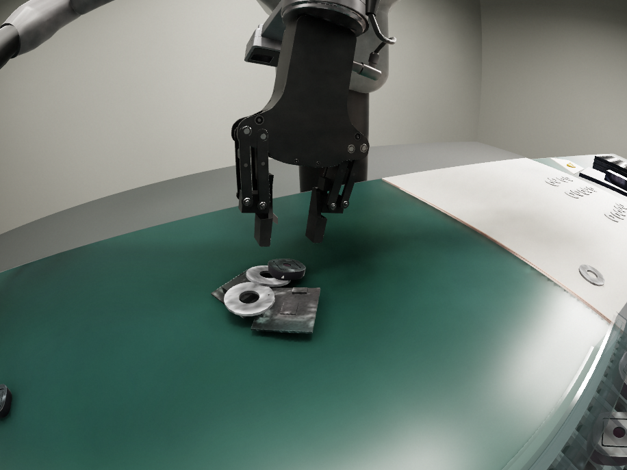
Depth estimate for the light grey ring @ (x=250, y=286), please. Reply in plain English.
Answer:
About 18.3 cm.
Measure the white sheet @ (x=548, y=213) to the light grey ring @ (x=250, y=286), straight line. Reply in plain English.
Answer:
Best guess: 39.7 cm.
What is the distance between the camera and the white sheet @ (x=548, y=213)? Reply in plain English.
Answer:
28.6 cm or so.
